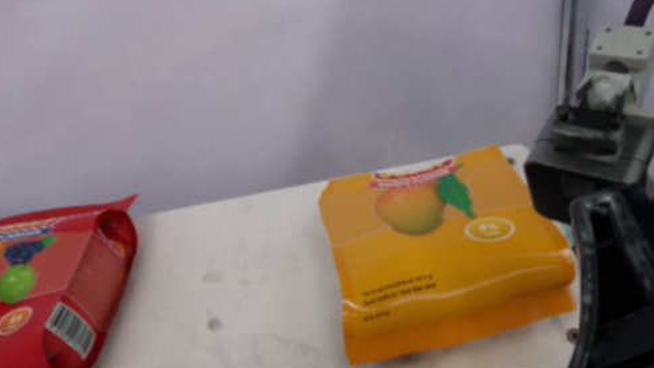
distance camera the spot at (x=446, y=293)
Use cm. Don't use digits. Thirty centimetres
Estimate the camera's range to the orange candy bag seen at (x=470, y=237). Use cm. Don't use digits. Thirty-one centimetres
Estimate the distance from the camera to the spot at (x=562, y=248). Use cm. Don't use digits. Thirty centimetres
How far does the camera sit from the spot at (x=125, y=348) (cm)? Don't use digits. Forty centimetres
